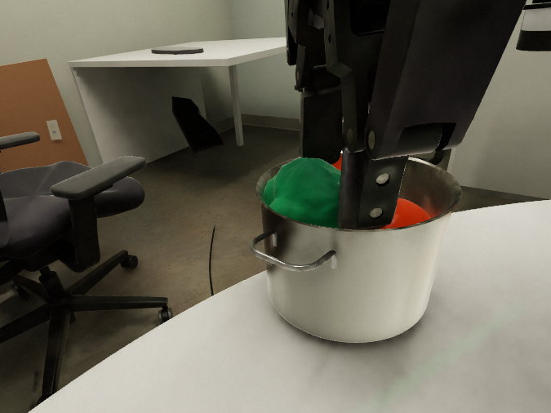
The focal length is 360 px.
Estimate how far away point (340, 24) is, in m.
0.10
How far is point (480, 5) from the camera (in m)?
0.07
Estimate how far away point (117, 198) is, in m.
0.94
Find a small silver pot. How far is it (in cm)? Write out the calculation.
Location: (382, 267)
Edge pixels: (257, 236), (439, 256)
Size in the image = √((439 − 257)² + (256 − 236)²) = 183 px
True size ≈ 8.1 cm
Distance from the camera = focal length × true size ÷ size in the image = 360 × 8.1 ÷ 183 = 15.9 cm
